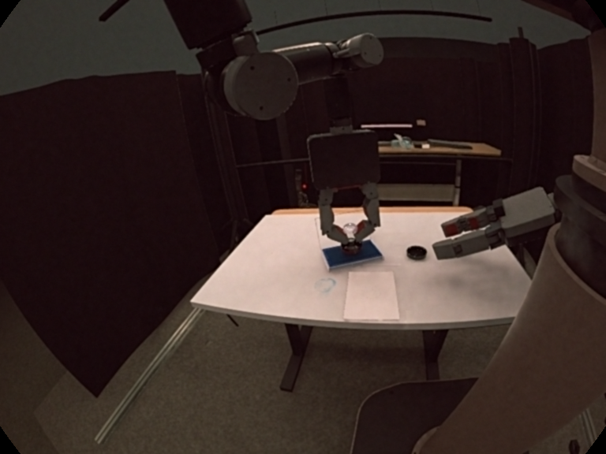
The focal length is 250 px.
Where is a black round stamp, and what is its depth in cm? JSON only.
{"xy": [353, 227], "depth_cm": 56.8}
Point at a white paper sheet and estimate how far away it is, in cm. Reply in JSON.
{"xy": [375, 291], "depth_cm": 48.7}
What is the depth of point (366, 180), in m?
0.513
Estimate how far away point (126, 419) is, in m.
0.673
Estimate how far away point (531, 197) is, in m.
0.356
